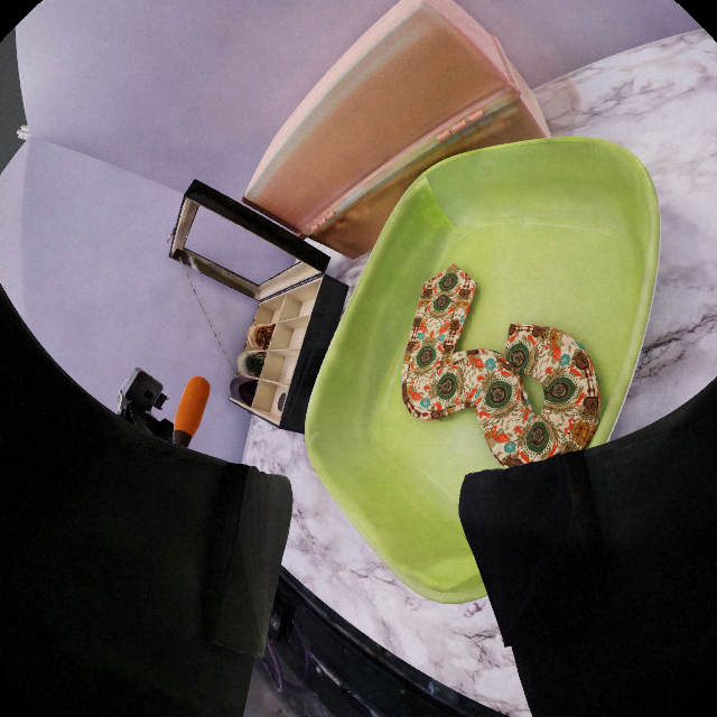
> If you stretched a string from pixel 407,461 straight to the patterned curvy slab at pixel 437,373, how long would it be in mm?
94
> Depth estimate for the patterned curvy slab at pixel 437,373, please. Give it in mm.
316
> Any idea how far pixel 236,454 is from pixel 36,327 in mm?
581
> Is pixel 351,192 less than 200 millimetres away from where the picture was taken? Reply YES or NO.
NO
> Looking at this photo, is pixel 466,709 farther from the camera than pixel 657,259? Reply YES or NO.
YES
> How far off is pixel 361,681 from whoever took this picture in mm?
244
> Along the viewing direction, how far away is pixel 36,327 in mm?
483
